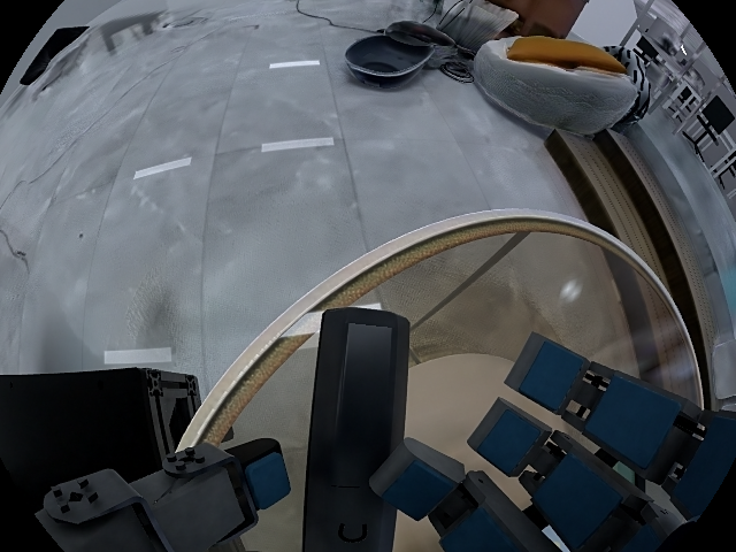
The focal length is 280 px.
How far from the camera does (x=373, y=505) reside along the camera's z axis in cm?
9.6

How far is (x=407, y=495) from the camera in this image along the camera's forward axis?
0.081 metres

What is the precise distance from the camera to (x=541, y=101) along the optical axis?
2.522 feet

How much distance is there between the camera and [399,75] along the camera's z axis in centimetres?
87.5

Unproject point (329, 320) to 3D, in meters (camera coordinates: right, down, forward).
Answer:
(-0.018, 0.021, 0.133)

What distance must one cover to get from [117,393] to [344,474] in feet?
0.801

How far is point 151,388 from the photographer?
0.204 meters

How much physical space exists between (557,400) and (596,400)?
0.055 ft

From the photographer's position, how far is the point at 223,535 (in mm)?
60

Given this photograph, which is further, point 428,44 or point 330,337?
point 428,44

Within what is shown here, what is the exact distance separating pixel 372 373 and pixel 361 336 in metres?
0.017

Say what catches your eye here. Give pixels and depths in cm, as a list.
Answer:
- black open container [370, 53]: 105.9 cm
- orange pillow [569, 56]: 68.4 cm

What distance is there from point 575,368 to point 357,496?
0.339 feet

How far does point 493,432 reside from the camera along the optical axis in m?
0.094

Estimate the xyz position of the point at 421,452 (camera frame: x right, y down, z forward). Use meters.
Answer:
(0.020, 0.067, 0.091)

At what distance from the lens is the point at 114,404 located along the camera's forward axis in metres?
0.174

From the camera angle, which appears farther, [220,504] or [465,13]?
[465,13]

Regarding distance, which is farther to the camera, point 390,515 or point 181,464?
point 390,515
